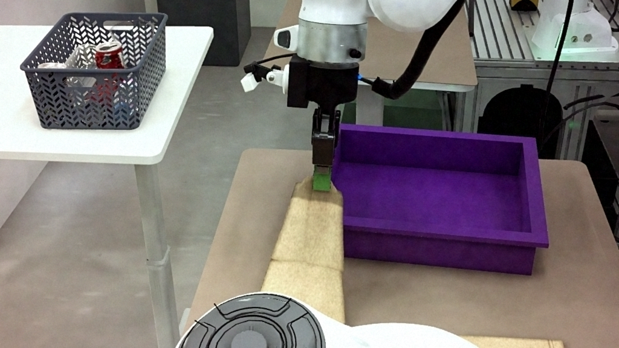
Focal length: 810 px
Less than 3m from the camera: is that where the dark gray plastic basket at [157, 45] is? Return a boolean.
true
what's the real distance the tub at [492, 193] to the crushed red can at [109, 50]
roughly 0.81m
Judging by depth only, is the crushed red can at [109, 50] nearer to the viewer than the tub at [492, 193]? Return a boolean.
false
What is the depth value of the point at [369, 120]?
roughly 1.93m
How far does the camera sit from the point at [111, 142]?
roughly 1.50m
